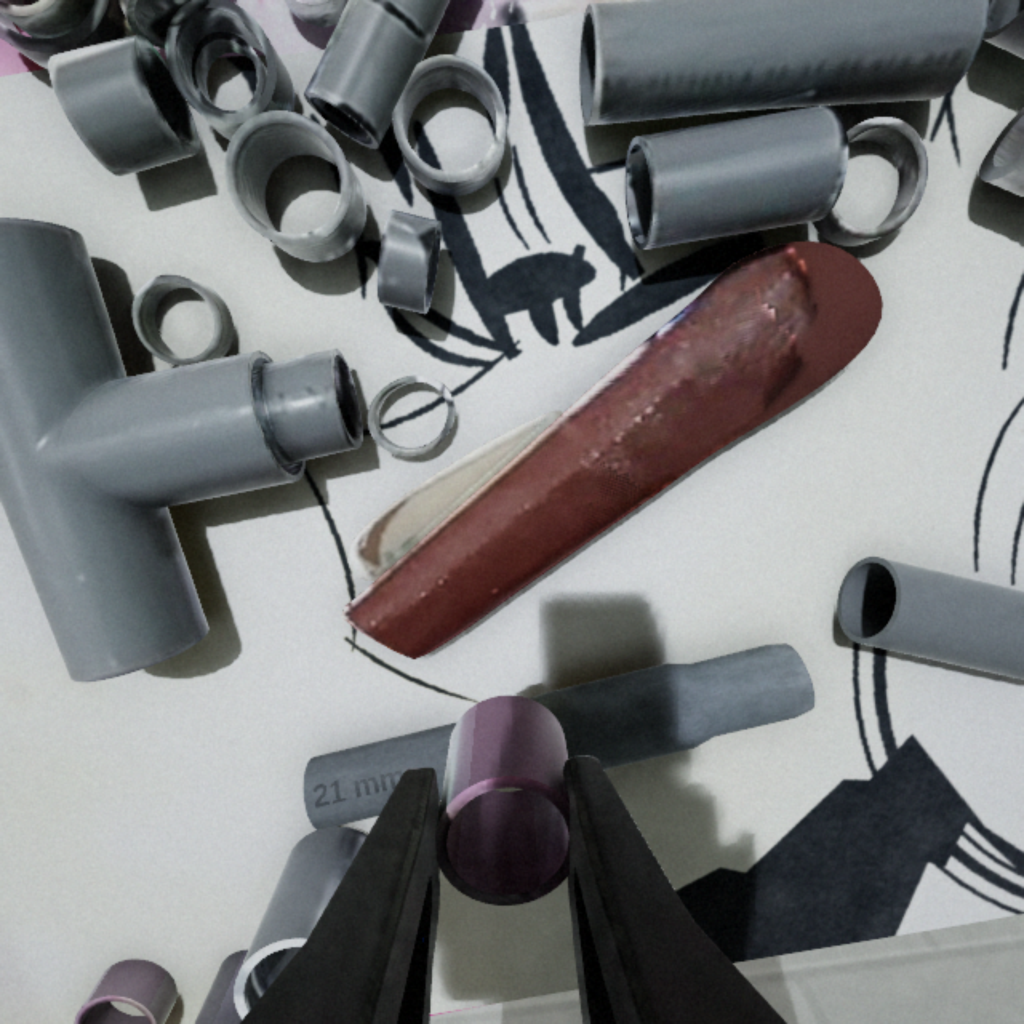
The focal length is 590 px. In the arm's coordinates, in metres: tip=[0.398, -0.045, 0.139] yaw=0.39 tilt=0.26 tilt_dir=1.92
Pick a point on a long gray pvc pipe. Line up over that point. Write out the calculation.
Long gray pvc pipe: at (648, 708)
Where the gripper would land: (494, 606)
Error right in the picture ≈ 0.043 m
Error up in the picture ≈ -0.027 m
Picture right, in the arm's axes = (cos(yaw), sin(yaw)) = (cos(0.39), sin(0.39)) = (0.925, 0.380)
Picture up, in the arm's axes = (-sin(yaw), cos(yaw)) = (-0.380, 0.925)
Move = error right × picture right + error up × picture up = 0.043 × (0.925, 0.380) + (-0.027) × (-0.380, 0.925) = (0.050, -0.009) m
Target = tip + move = (0.398, -0.045) + (0.050, -0.009) = (0.448, -0.054) m
Distance to move = √(0.050² + (-0.009)²) = 0.051 m
Lined up already (within 0.02 m)? 0.051 ≥ 0.02, so no
